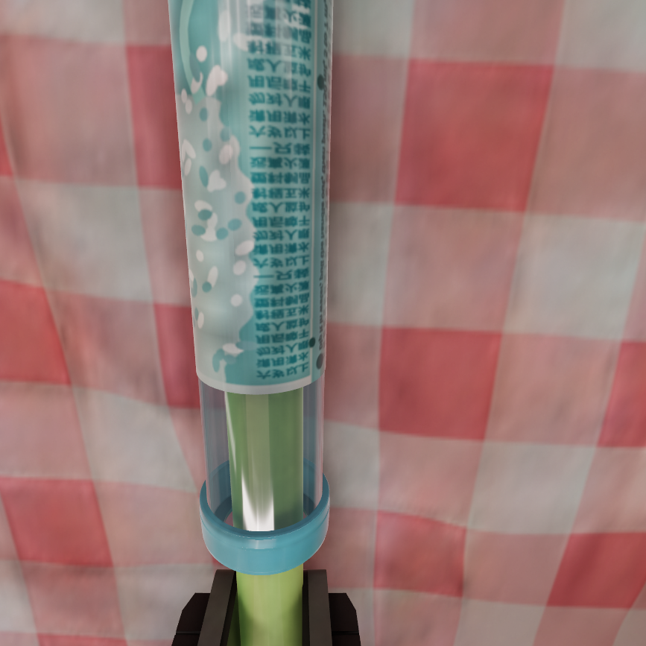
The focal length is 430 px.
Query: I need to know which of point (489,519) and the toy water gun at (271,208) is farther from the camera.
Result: point (489,519)
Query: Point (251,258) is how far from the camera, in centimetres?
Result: 7.2 cm
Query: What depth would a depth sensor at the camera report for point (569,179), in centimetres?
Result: 10.6 cm
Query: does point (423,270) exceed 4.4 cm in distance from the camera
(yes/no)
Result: yes
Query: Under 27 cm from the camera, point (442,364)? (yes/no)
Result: yes
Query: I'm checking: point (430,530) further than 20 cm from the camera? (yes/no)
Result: no
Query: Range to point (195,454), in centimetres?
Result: 12.3 cm
